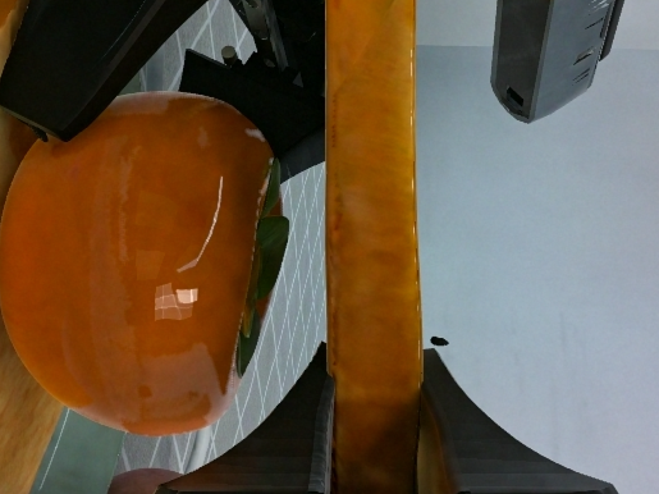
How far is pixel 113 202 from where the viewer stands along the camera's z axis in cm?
19.3

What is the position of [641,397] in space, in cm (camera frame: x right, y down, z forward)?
(31.1, 15.0, 96.9)

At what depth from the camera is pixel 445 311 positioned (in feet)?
3.529

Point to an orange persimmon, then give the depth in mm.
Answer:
[159,256], 191 mm

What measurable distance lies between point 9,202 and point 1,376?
0.043 meters

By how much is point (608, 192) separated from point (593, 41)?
0.991 metres

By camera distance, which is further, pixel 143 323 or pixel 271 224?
pixel 271 224

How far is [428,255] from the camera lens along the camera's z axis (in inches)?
45.22

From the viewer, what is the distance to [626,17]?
1.448 m

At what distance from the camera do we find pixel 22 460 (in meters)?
0.243

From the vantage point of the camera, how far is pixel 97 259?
7.52 inches

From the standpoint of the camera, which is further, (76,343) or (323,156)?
(323,156)

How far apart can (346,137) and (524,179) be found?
109.9cm

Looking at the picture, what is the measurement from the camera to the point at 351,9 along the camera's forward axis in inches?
7.19

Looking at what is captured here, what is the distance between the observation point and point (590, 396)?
0.974 metres

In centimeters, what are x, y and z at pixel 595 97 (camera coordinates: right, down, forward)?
(37.9, -21.2, 138.4)

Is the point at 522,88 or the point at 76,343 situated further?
the point at 522,88

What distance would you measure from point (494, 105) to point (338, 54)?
1236 mm
